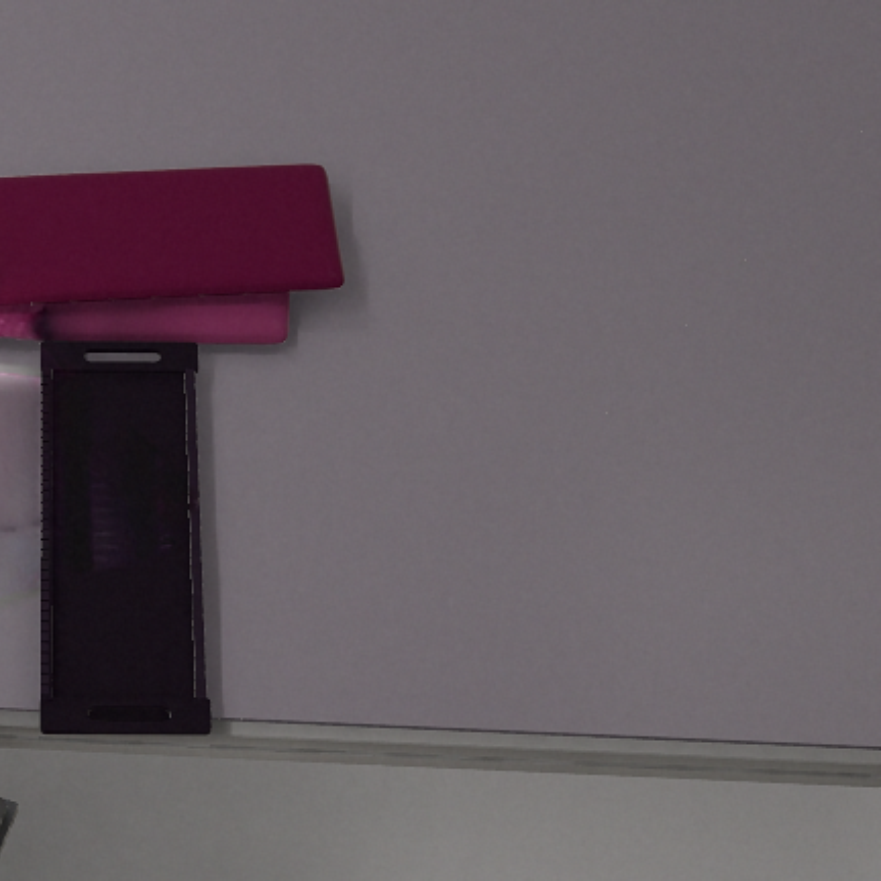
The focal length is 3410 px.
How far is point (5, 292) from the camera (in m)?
3.37
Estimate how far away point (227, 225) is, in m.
3.43
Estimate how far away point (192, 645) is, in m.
3.14
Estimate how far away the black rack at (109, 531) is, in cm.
321.9
